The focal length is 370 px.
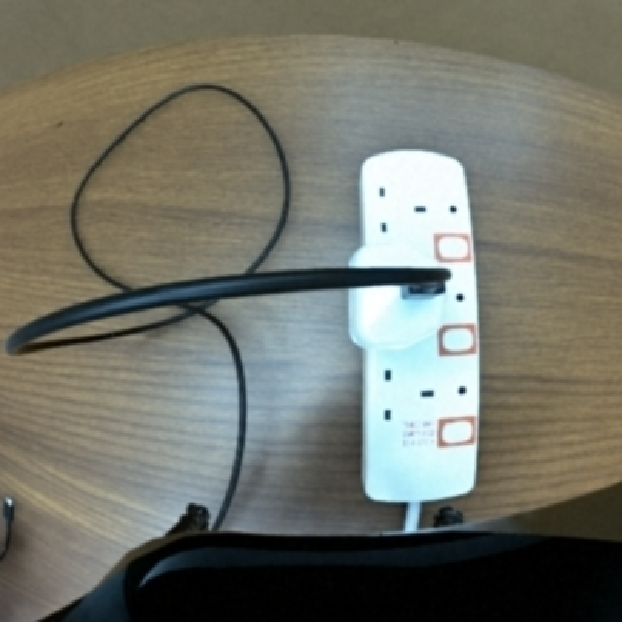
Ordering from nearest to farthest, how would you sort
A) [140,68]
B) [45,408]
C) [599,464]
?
[599,464], [45,408], [140,68]

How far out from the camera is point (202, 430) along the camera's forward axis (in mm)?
229

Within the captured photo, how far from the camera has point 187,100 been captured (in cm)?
25.2

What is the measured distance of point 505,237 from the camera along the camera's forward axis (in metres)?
0.222

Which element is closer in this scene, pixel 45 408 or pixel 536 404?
pixel 536 404

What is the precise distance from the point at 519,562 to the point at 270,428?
0.224 m

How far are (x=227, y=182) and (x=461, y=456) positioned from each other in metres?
0.231

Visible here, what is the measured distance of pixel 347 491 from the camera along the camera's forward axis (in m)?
0.218

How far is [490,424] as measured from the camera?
0.699ft

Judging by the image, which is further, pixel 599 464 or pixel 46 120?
pixel 46 120

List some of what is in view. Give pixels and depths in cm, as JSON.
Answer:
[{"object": "black charging cable", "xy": [147, 294], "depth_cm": 5.7}]

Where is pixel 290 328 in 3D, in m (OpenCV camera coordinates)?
(-0.013, 0.011, 0.230)

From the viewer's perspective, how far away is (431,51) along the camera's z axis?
0.239m

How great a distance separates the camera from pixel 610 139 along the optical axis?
0.719 ft

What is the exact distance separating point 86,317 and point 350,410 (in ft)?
0.610

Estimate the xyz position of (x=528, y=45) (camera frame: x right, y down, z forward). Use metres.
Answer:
(0.179, -0.213, 0.208)

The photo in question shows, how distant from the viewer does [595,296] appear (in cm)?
21.2

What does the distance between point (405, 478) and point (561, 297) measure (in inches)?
6.26
